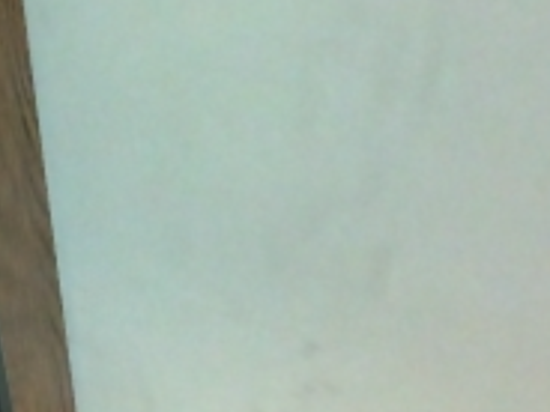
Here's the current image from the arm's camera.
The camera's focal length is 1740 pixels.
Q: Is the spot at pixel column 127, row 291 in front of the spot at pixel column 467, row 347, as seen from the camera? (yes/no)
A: No.
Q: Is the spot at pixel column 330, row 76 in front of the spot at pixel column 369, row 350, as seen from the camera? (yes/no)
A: Yes.
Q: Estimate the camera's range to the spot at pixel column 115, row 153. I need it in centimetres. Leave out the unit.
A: 71.3
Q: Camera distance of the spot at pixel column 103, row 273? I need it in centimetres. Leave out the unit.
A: 81.7
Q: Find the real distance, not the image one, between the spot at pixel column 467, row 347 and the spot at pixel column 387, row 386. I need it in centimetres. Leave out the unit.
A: 7.3
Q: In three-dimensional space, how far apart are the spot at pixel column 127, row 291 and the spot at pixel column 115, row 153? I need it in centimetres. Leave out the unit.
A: 12.4
